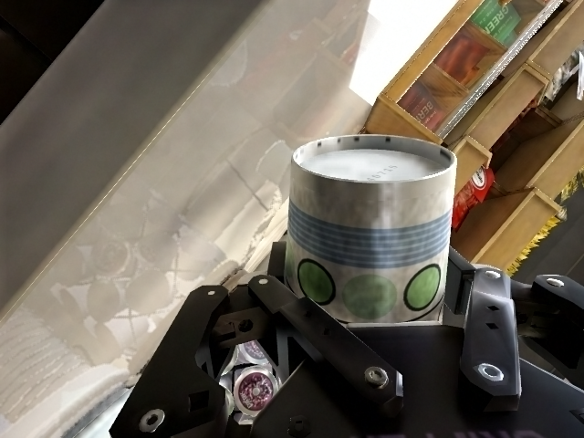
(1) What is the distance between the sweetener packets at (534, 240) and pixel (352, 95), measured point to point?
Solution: 16.6 in
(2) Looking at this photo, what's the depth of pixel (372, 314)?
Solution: 4.3 in
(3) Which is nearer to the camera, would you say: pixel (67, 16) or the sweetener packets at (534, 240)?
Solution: pixel (67, 16)
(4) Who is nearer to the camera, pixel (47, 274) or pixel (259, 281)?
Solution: pixel (47, 274)
